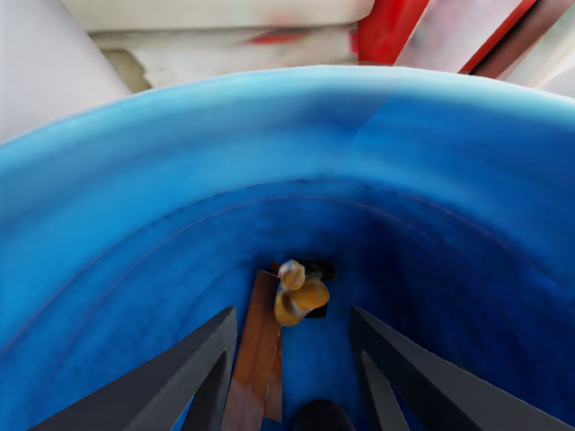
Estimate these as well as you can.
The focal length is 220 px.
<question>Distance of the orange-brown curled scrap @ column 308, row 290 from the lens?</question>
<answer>12 centimetres</answer>
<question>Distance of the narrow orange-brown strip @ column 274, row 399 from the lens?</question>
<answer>13 centimetres</answer>
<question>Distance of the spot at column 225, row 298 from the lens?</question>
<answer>15 centimetres</answer>
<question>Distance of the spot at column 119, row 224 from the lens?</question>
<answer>5 centimetres</answer>
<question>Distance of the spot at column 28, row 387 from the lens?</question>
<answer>7 centimetres</answer>
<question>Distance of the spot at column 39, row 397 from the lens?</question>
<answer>8 centimetres</answer>
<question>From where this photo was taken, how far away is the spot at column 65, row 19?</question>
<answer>7 centimetres</answer>
